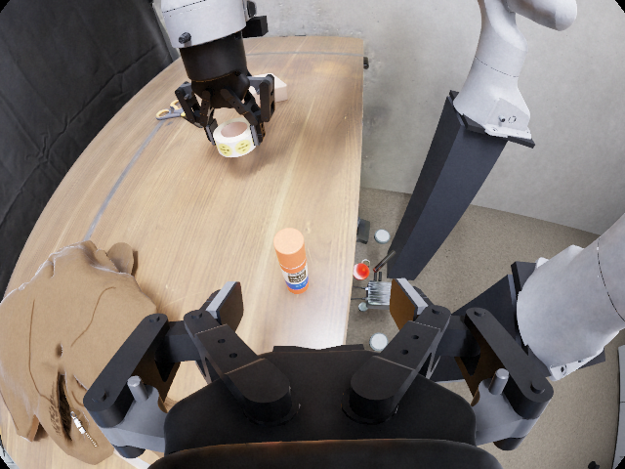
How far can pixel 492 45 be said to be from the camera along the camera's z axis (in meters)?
0.343

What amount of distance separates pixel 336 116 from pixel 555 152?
1.358m

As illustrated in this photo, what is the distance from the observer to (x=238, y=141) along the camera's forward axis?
0.333 m

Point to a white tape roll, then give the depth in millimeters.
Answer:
(231, 139), 335 millimeters

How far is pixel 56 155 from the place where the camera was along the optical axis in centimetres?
48.3

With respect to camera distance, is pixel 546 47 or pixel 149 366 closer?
pixel 149 366

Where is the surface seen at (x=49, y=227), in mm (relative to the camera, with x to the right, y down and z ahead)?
(-589, -16, 381)

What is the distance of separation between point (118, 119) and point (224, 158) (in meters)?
0.482

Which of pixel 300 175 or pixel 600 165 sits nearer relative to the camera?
pixel 300 175

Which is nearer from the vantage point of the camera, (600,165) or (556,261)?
(556,261)

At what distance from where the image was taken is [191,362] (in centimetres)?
26.3

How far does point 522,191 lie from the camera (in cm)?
124.5

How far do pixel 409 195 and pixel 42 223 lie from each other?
166.3cm

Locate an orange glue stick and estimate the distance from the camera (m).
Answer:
[299, 276], 0.262 m

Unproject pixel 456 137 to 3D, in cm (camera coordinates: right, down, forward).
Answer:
(33.6, -22.7, 52.5)

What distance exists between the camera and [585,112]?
690mm

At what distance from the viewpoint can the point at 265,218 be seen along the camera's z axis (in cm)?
36.7

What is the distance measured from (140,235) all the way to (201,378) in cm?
24.3

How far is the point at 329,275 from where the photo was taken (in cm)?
31.9
